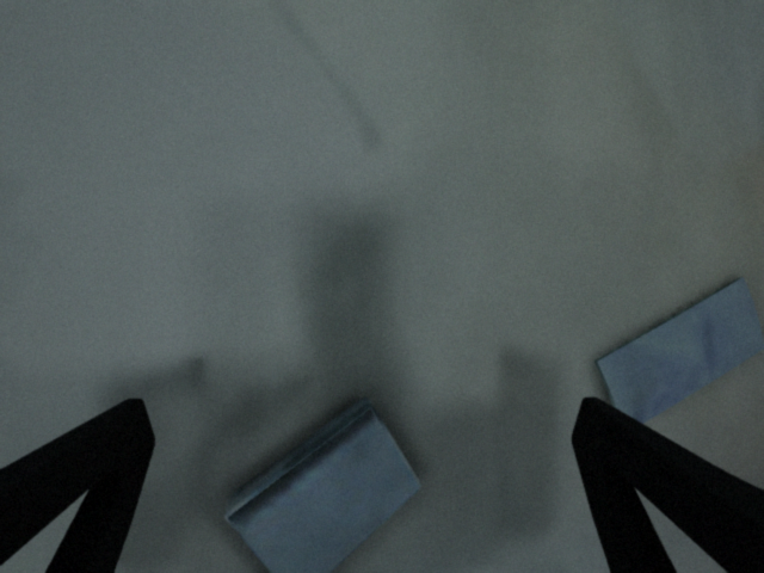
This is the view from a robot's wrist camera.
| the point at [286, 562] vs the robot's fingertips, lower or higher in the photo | lower |
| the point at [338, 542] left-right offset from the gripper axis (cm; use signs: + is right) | -1.1 |
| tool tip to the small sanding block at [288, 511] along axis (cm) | 1.8 |
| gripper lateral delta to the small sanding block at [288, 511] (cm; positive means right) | -2.6 |
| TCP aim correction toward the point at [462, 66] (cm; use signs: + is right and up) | [3.3, 6.7] |
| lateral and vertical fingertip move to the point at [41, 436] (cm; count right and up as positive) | [-9.9, -3.0] |
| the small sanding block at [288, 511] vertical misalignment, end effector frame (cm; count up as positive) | -5.8 |
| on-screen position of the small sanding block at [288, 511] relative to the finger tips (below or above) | below |
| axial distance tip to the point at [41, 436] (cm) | 2.4 |
